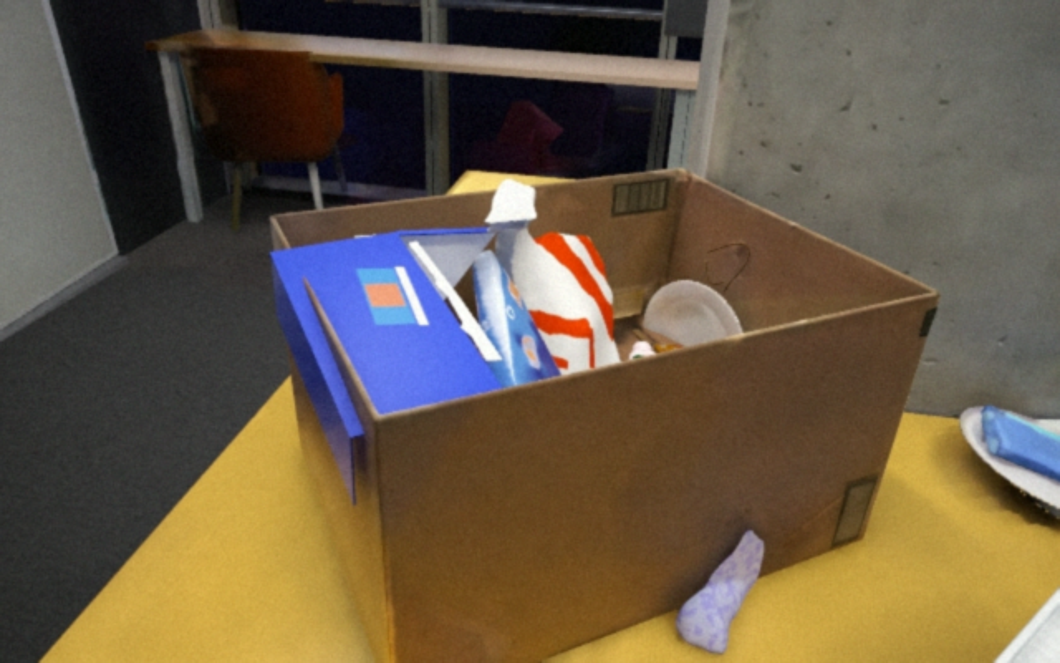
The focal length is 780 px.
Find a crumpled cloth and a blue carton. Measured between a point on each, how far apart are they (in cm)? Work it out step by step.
Crumpled cloth: pixel (711, 612), depth ≈ 64.3 cm
Blue carton: pixel (404, 309), depth ≈ 59.5 cm
Difference in the image plane ≈ 34.8 cm
Depth difference = 64.3 - 59.5 = 4.8 cm
Straight-line distance = √(difference in the image plane² + depth difference²) = √(34.8² + 4.8²) = 35.1 cm
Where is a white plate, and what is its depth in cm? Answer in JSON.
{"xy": [1049, 486], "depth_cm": 81.5}
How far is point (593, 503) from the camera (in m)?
0.566
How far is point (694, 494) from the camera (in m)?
0.613
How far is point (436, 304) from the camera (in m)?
0.604
